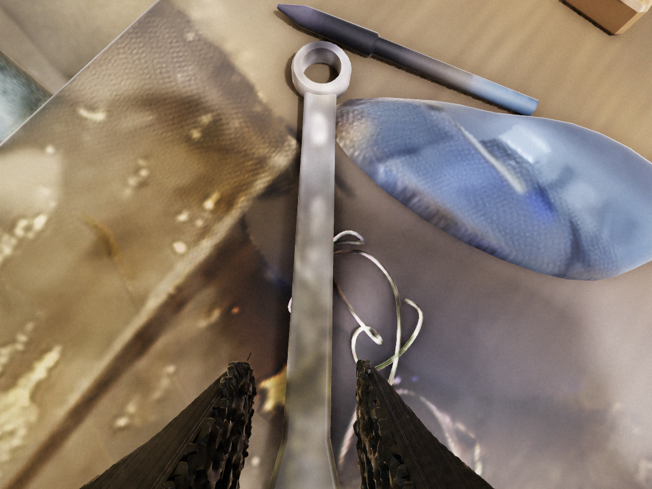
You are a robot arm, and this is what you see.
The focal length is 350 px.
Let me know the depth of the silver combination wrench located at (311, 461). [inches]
4.9 inches
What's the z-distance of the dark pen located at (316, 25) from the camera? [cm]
15.8 centimetres
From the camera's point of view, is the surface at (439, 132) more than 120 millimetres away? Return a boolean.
true
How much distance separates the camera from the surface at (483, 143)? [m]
0.146 metres
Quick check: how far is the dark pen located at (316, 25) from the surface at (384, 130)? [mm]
61 millimetres
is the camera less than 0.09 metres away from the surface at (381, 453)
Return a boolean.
true
